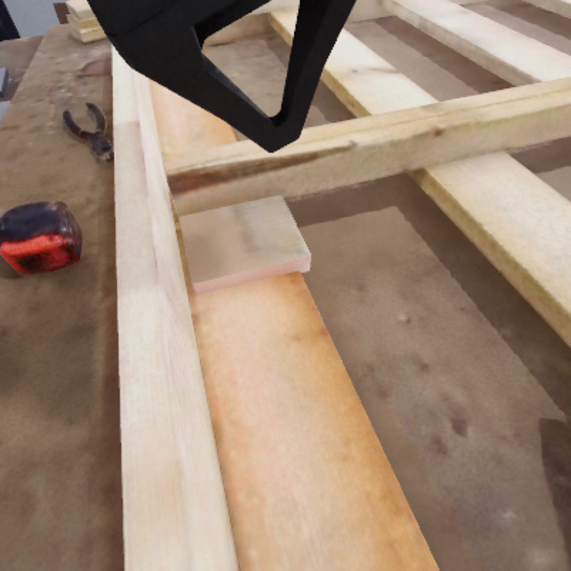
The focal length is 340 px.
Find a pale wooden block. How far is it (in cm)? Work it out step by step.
Position in the image: (249, 237)
Opposite edges: (187, 256), (299, 231)
Apparent size = √((299 − 187)² + (256 − 231)²) = 115 px
Real size ≈ 8.3 cm
Distance = focal length × real size ÷ apparent size = 340 × 8.3 ÷ 115 = 24.5 cm
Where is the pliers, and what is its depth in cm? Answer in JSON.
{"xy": [104, 146], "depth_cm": 42.1}
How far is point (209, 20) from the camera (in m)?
0.082
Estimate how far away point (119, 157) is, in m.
0.197
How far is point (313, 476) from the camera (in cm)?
16.8
